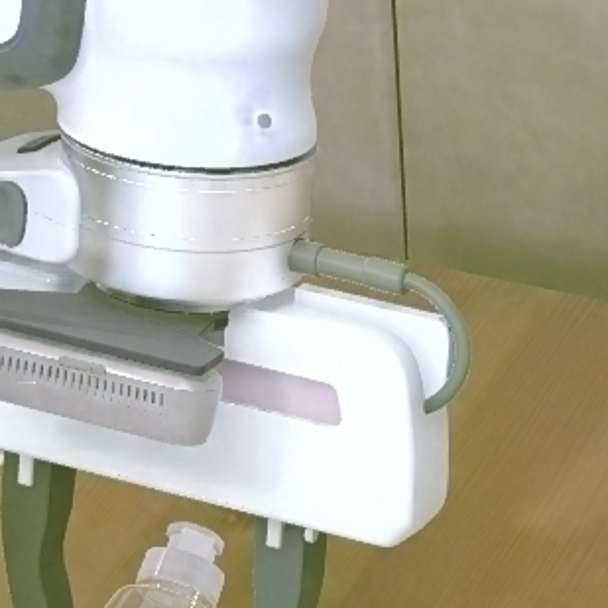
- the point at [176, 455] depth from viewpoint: 148 centimeters
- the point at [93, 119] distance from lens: 144 centimeters
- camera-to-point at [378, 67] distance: 194 centimeters
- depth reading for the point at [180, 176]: 143 centimeters
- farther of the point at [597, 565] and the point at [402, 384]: The point at [597, 565]
